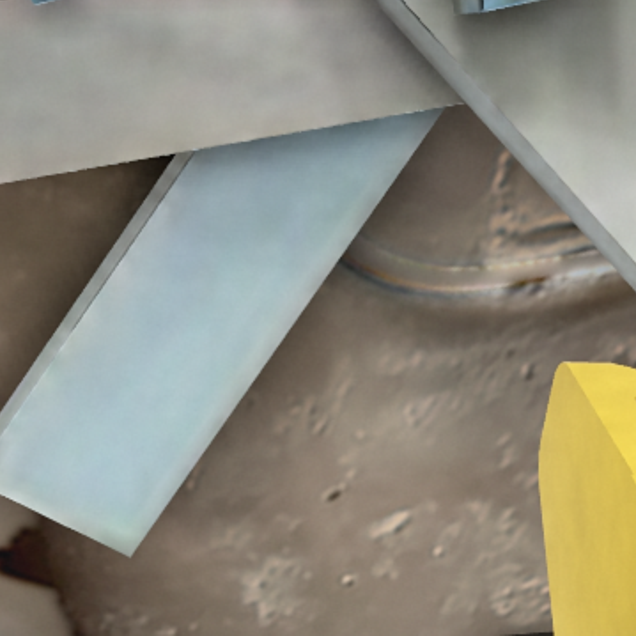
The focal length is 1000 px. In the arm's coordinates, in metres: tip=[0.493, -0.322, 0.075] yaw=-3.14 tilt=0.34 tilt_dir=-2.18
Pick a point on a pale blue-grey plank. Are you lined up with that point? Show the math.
Pale blue-grey plank: pixel (78, 433)
Where the gripper would land: (147, 56)
Error right in the image ≈ -0.024 m
Error up in the image ≈ -0.102 m
Image right, in the arm's axes = (cos(yaw), sin(yaw)) = (cos(-3.14), sin(-3.14)) = (-1.000, -0.002)
Image up, in the arm's axes = (-sin(yaw), cos(yaw)) = (0.002, -1.000)
Move = error right × image right + error up × image up = -0.024 × (-1.000, -0.002) + (-0.102) × (0.002, -1.000) = (0.024, 0.102) m
New position = tip + move = (0.493, -0.322) + (0.024, 0.102) = (0.517, -0.220) m
Distance to move = √(0.024² + 0.102²) = 0.105 m
Lined up (within 0.02 m)? 0.105 ≥ 0.02, so no
